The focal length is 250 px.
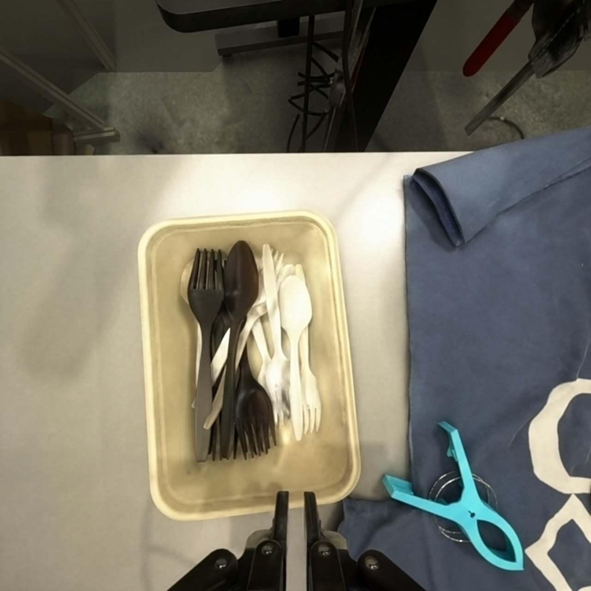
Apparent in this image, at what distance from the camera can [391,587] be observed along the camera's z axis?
92 mm

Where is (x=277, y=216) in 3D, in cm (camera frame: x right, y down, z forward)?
(-1.4, -6.1, 19.7)

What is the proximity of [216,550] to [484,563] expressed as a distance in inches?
10.73

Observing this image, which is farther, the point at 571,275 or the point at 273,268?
the point at 571,275

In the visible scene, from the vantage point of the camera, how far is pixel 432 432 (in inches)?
9.19

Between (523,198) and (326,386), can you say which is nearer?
(326,386)

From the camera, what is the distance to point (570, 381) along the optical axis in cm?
23.7

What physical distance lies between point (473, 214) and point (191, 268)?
0.852ft

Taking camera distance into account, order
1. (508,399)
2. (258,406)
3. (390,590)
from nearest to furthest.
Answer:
(390,590) < (258,406) < (508,399)

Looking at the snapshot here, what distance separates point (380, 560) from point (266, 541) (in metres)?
0.05

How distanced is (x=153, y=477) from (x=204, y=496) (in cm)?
4.0

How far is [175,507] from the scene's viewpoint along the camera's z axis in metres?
0.18

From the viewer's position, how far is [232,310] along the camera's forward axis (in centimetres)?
21.9

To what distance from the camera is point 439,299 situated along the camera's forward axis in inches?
9.60

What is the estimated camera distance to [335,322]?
20.0 cm

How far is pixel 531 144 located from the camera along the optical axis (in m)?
0.25

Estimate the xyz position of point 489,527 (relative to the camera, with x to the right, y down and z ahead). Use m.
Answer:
(0.174, 0.207, 0.227)
